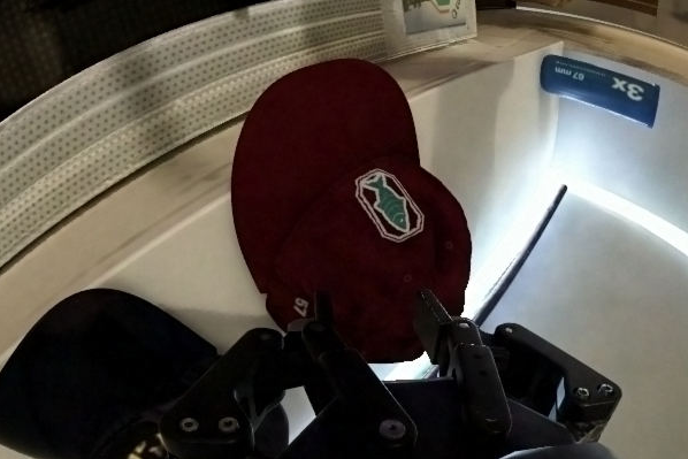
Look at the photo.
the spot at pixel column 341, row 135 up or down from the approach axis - Up.
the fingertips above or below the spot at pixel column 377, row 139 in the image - Below.
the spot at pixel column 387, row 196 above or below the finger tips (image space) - Above.
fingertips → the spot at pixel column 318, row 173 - 9.4 cm.
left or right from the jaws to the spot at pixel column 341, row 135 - Left.
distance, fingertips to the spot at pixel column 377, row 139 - 13.0 cm.
